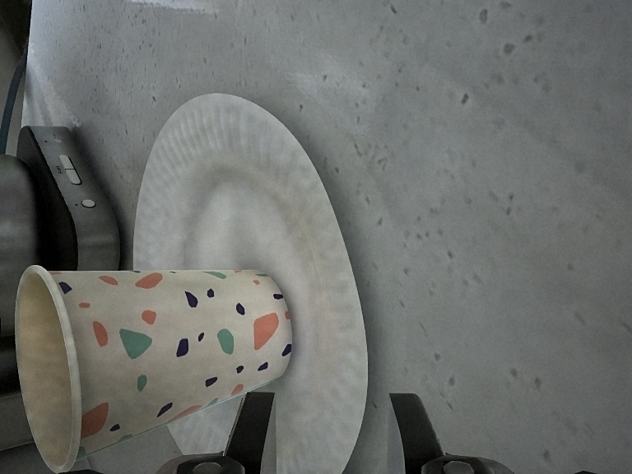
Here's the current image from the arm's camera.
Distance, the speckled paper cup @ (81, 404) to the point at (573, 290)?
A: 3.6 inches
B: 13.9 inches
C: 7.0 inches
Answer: C
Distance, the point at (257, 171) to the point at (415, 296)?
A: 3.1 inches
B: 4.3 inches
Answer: B
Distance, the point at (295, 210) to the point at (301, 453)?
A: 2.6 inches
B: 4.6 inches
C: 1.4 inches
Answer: B
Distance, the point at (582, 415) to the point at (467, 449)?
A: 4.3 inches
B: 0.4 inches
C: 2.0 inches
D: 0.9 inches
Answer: C
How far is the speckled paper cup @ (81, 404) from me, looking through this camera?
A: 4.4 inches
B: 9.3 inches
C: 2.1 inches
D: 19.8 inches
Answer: B
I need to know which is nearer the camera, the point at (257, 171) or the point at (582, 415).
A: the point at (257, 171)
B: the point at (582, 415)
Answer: B
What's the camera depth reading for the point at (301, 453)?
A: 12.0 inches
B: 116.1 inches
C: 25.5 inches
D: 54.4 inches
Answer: A
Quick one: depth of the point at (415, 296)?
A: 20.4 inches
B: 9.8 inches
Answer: B
